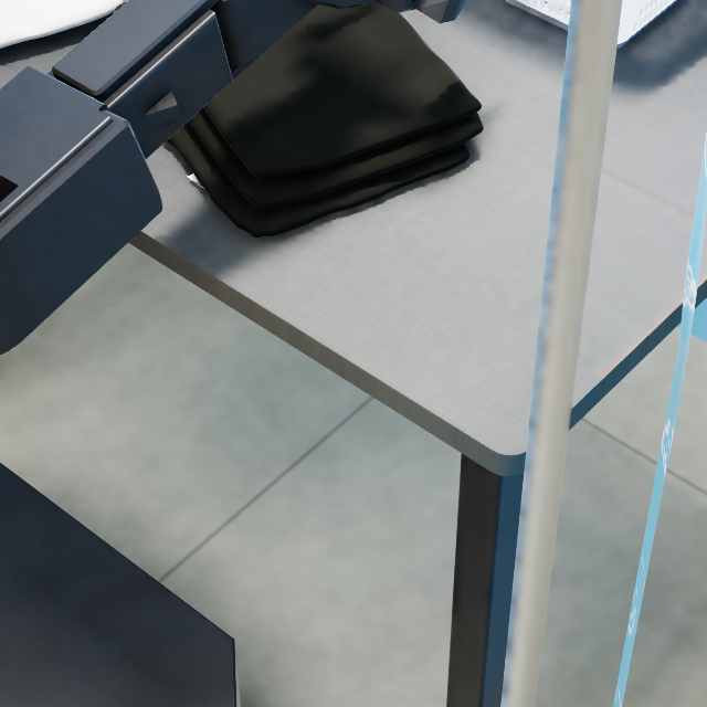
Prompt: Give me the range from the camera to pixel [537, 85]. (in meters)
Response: roughly 1.41 metres

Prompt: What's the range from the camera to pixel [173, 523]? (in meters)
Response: roughly 2.05 metres

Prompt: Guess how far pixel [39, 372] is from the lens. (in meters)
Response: roughly 2.21 metres

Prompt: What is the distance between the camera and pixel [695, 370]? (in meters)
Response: roughly 2.21 metres

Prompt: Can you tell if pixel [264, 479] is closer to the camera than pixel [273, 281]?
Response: no

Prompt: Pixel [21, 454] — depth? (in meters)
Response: roughly 2.12 metres

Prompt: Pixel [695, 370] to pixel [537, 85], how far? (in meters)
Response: roughly 0.88 metres

